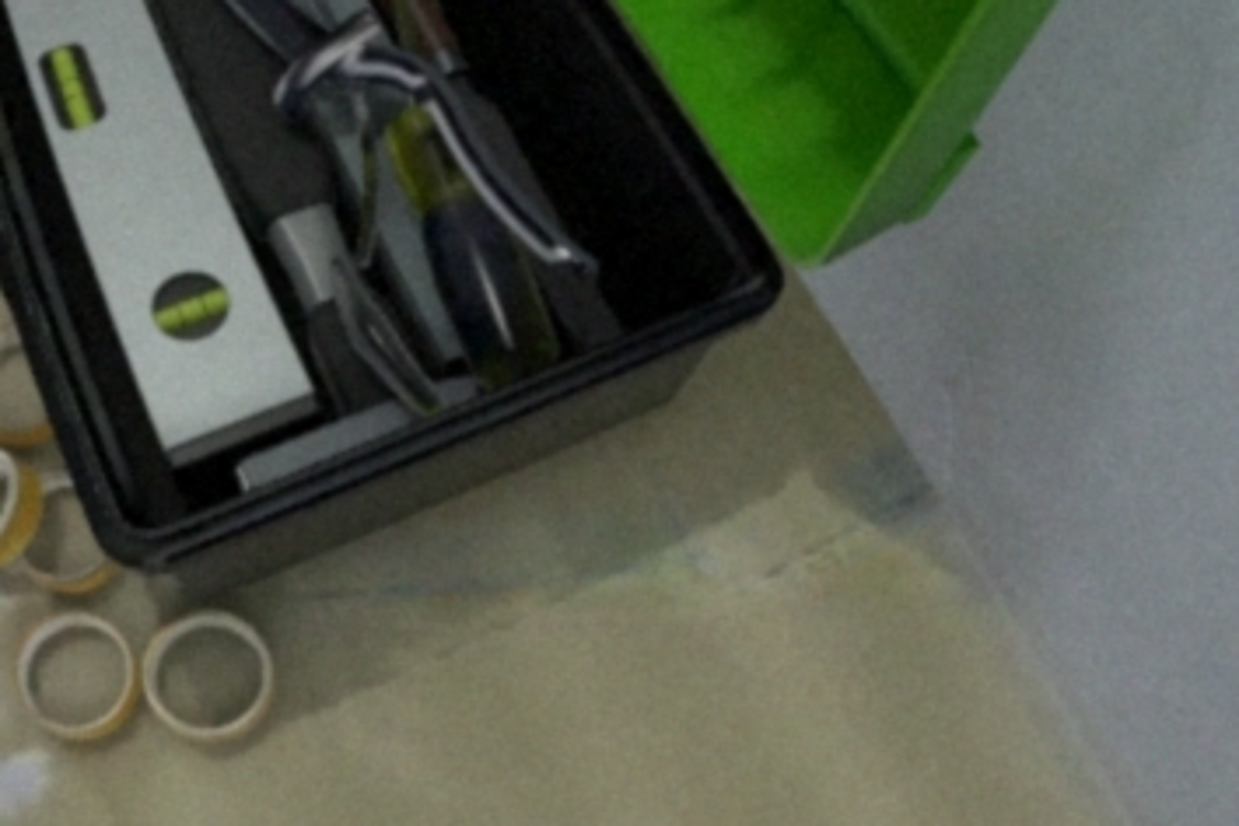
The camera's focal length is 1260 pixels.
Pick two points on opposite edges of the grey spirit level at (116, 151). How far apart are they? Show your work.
True size ≈ 5.0 cm
Endpoints: (59, 174), (195, 120)
Apparent size = sqrt((195 - 59)^2 + (174 - 120)^2) = 146 px
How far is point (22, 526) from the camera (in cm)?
34.8
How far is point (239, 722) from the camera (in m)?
0.339
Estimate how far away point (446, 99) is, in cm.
39.2
